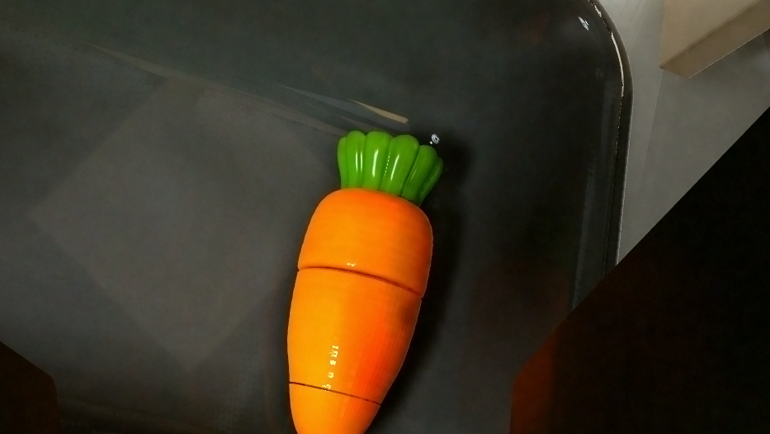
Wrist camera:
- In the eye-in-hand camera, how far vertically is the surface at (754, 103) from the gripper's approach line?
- Up: 1.5 centimetres
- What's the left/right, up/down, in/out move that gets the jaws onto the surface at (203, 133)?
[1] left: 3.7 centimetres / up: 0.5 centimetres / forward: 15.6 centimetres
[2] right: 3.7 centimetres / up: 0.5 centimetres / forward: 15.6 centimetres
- 1
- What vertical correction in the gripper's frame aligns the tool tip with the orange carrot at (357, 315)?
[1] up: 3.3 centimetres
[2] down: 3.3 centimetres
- 2
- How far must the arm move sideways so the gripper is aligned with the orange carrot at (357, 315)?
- Right: 1.0 centimetres
